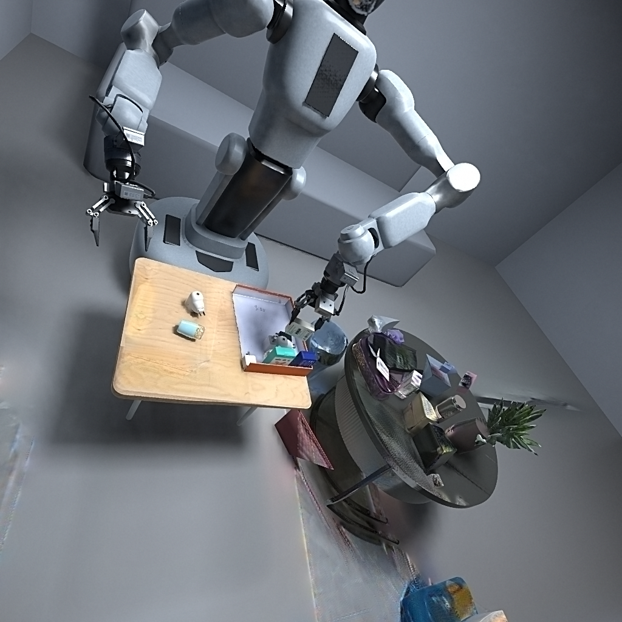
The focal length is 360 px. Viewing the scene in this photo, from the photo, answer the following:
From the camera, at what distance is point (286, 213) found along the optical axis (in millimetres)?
2066

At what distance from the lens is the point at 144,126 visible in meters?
0.823

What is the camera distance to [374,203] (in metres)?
2.481

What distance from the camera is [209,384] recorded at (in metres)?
0.949

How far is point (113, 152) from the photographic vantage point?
2.552 ft

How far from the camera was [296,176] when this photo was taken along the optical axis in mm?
1155

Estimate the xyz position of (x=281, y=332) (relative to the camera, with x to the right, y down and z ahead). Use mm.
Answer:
(-98, 72, 1191)

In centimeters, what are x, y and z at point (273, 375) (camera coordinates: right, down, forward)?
(-11.6, 19.6, 108.7)

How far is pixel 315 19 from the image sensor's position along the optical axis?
833 millimetres

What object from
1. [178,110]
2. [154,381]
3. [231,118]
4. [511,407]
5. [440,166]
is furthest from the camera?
[231,118]

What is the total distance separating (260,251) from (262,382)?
764mm

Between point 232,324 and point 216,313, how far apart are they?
0.060m

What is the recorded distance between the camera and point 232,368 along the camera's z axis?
102.0cm

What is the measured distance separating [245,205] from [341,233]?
465mm

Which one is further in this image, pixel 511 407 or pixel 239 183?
pixel 511 407

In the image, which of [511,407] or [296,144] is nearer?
[296,144]

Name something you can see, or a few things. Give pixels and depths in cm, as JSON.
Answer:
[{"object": "dark box", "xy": [424, 441], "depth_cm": 110.8}, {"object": "white box", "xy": [299, 325], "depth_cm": 102.6}, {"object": "plant", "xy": [503, 422], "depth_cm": 114.6}]

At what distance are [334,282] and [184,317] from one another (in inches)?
17.80
